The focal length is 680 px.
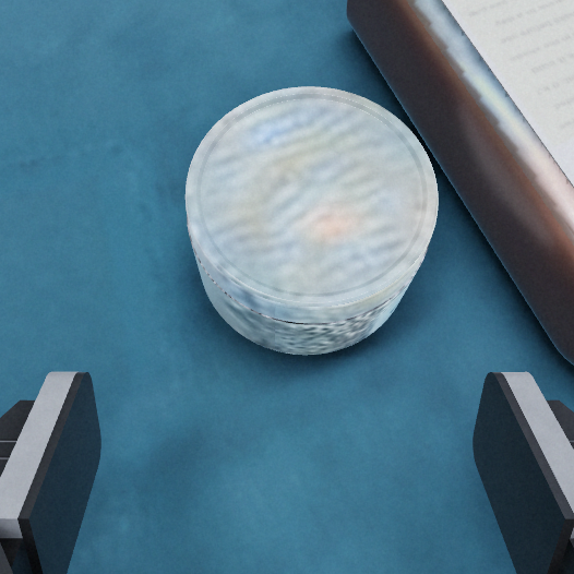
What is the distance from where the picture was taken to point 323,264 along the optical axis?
0.155 meters

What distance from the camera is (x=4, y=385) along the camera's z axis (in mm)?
181

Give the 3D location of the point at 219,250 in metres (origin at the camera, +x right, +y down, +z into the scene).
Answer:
(-0.015, -0.008, 0.156)

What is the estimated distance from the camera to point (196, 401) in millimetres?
181

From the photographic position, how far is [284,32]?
228 millimetres

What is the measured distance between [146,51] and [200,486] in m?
0.139

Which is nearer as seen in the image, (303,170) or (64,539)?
(64,539)

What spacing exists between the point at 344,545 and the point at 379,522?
0.034 feet

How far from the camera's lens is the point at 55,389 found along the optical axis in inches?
4.66

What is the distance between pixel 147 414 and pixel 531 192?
11.1 centimetres

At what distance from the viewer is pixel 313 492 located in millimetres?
173

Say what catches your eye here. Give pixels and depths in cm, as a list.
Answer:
- round jar (252, 326): 17.1 cm

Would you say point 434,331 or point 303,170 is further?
point 434,331

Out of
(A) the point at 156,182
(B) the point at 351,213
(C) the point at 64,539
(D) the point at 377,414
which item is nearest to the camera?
(C) the point at 64,539

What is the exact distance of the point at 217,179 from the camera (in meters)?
0.163

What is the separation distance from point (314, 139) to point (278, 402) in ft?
0.225

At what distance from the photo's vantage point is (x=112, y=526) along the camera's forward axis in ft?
0.551

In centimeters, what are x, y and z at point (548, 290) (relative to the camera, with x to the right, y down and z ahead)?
(6.5, 0.1, 17.2)
